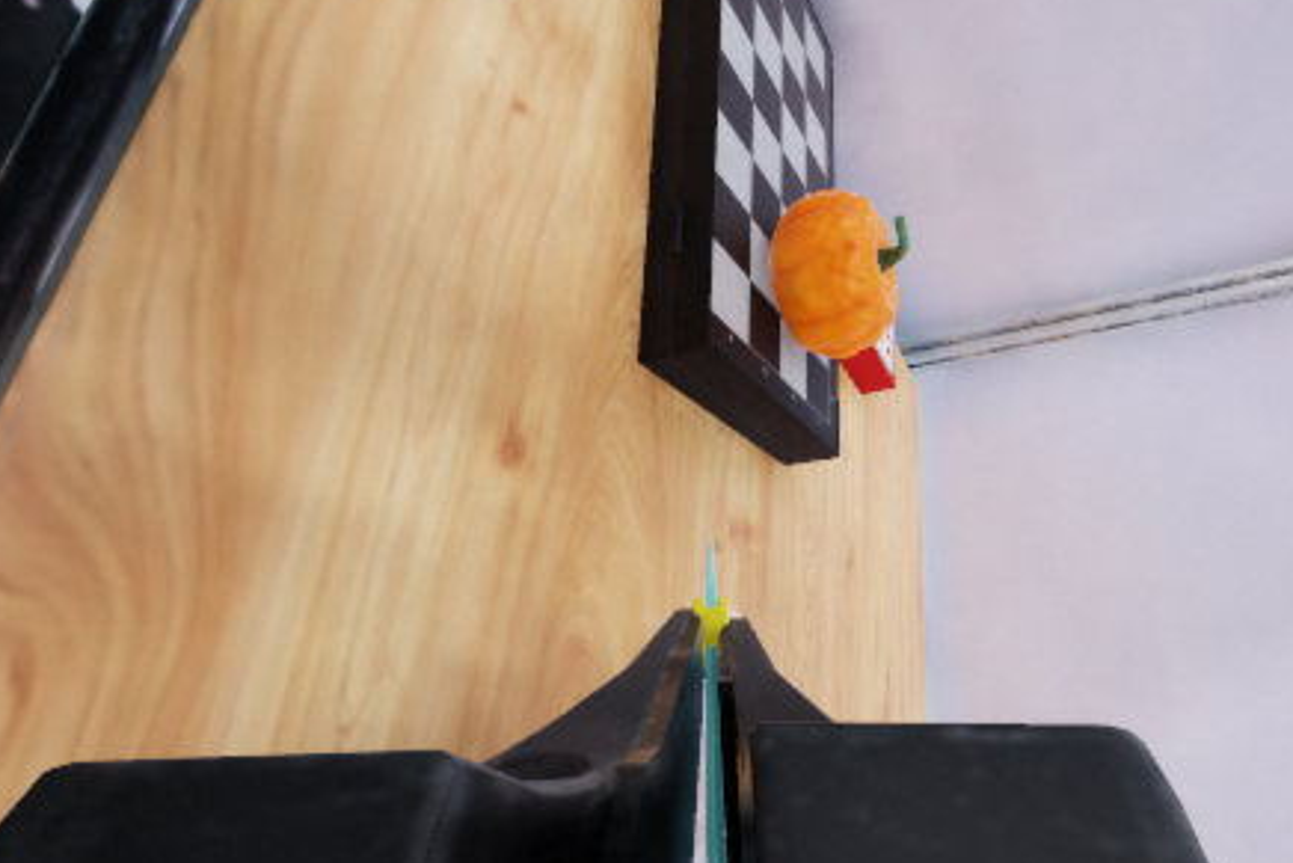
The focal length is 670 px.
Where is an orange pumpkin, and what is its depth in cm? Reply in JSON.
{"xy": [825, 241], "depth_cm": 31.7}
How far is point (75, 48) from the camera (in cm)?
14.9
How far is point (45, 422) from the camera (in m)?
0.13
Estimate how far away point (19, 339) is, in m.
0.13
